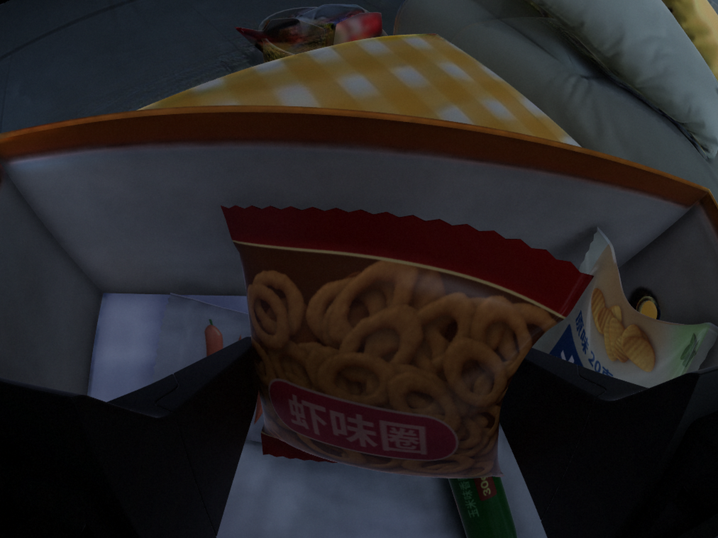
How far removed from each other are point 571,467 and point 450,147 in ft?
0.283

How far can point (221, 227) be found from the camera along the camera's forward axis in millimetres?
126

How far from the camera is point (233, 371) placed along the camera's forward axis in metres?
0.082

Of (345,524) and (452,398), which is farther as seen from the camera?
(345,524)

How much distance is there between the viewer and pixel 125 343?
6.04 inches

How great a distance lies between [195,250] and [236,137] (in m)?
0.063

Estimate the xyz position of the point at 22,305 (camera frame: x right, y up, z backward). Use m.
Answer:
(-0.118, -0.012, -0.095)

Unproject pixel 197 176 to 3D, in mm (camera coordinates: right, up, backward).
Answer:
(-47, 27, -102)

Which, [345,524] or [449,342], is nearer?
[449,342]

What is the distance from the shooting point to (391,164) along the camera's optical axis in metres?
0.105

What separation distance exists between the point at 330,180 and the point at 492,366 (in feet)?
0.230

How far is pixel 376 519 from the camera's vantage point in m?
0.136

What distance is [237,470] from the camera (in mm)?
137

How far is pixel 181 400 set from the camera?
6.0 centimetres

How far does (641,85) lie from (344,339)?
22.03 inches

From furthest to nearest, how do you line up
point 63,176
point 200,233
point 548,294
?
point 200,233 > point 63,176 > point 548,294

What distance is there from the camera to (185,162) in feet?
0.314
